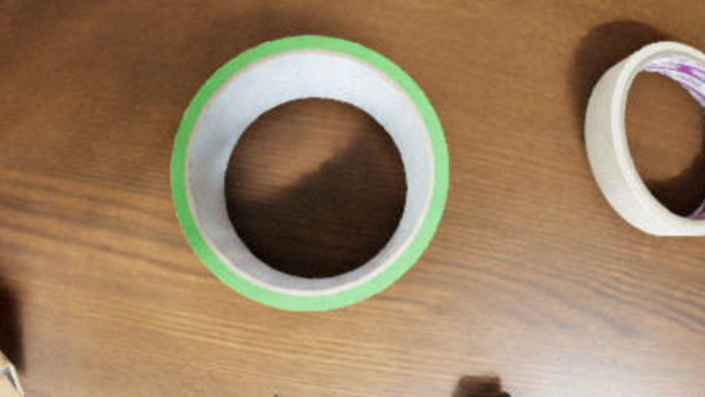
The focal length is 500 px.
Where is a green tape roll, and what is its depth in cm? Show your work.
Position in the image: (306, 61)
Edges: (170, 172), (448, 172)
Apparent size = 448 - 170 = 278 px
Real size ≈ 8.9 cm
Depth = focal length · real size / apparent size = 500 · 8.9 / 278 = 16.0 cm
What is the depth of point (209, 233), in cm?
15.4
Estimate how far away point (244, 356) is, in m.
0.203
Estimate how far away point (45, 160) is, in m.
0.195
